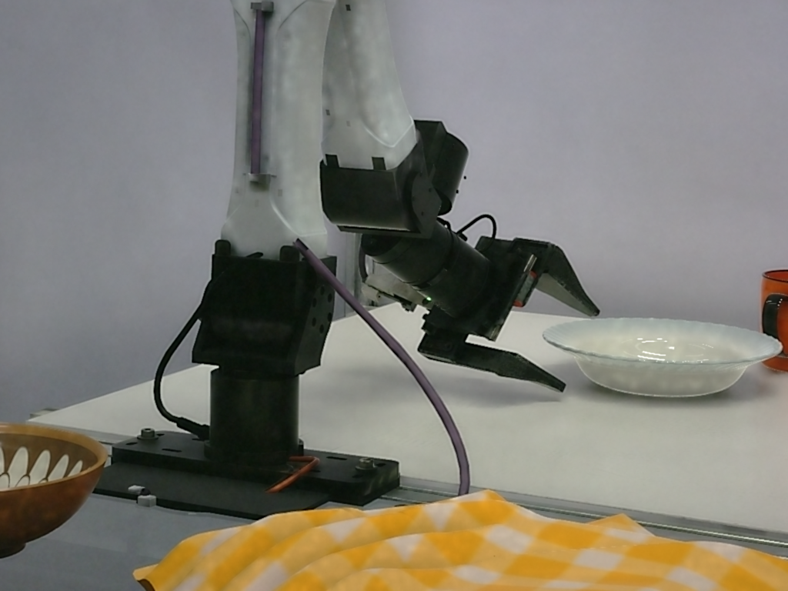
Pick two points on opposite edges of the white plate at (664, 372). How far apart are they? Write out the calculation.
Real size: about 16.3 cm
Opposite edges: (566, 352), (758, 362)
Size in the image = sqrt((758 - 566)^2 + (362 - 352)^2) = 192 px
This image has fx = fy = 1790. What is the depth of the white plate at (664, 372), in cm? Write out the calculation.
Distance = focal length * real size / size in the image = 1790 * 16.3 / 192 = 152.0 cm
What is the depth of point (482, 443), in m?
1.361
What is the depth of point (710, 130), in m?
1.892
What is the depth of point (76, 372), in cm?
160.4
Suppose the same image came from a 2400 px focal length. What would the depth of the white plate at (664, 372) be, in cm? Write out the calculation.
Distance = focal length * real size / size in the image = 2400 * 16.3 / 192 = 203.8 cm
